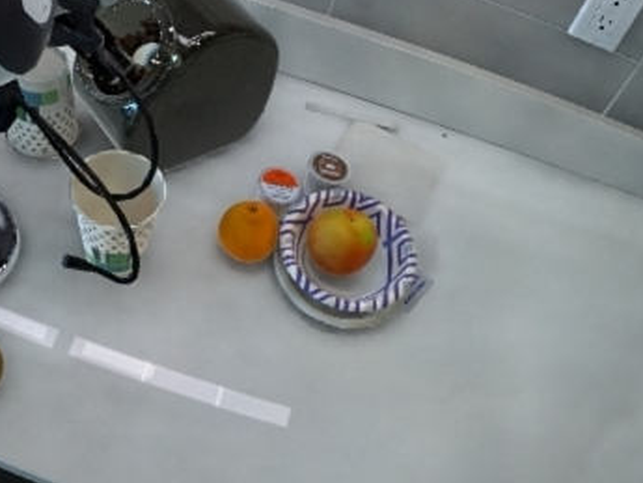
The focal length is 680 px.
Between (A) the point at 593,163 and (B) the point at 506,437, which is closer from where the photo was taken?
(B) the point at 506,437

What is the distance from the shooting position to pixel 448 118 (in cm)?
90.4

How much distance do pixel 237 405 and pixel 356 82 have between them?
0.460 m

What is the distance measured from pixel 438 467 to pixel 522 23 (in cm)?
51.9

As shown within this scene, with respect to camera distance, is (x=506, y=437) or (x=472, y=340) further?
(x=472, y=340)

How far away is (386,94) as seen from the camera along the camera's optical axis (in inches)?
34.95

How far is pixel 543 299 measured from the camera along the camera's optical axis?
2.638ft

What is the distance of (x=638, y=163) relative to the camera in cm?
90.6

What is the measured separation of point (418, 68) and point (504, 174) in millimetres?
190

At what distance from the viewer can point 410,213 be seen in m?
0.815

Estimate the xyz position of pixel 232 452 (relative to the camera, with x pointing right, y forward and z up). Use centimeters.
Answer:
(-7.8, 60.7, -19.7)

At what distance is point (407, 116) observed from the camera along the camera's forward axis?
0.908 m

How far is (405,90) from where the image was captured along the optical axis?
2.877 feet

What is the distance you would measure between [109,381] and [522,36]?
0.621 metres

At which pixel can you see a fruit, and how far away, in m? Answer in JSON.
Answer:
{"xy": [327, 243], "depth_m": 0.696}

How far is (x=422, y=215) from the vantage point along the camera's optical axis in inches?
32.34

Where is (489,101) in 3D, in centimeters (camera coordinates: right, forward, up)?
(22.5, 86.7, 17.9)
